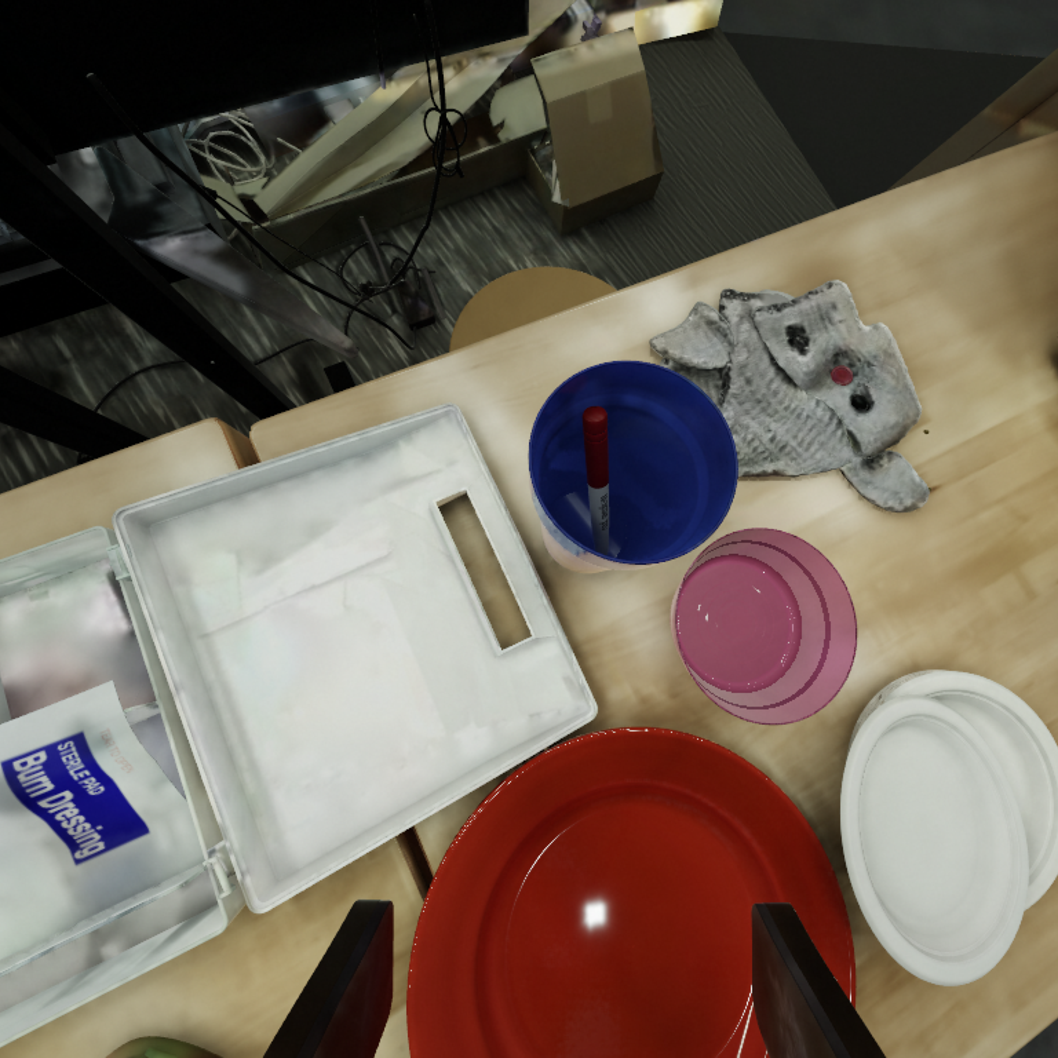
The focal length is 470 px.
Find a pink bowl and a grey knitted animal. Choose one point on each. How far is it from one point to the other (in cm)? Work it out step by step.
Pink bowl: at (740, 616), depth ~ 33.1 cm
Grey knitted animal: at (806, 369), depth ~ 37.2 cm
Offset across the image ~ 20.1 cm
Depth offset = 37.2 - 33.1 = 4.1 cm
Distance = sqrt(offset across the image**2 + depth offset**2) = sqrt(20.1**2 + 4.1**2) = 20.5 cm
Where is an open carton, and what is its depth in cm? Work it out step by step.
Position in the image: (588, 181)
Edges: (526, 150), (652, 115)
Apparent span = sqrt((652 - 526)**2 + (150 - 115)**2) = 131 px
True span ~ 37.1 cm
Distance = focal length * true span / apparent span = 470 * 37.1 / 131 = 133.1 cm
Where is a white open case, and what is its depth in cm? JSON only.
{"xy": [270, 715], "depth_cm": 28.0}
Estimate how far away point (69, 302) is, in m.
0.64
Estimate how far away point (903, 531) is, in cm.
36.3
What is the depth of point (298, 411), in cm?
33.1
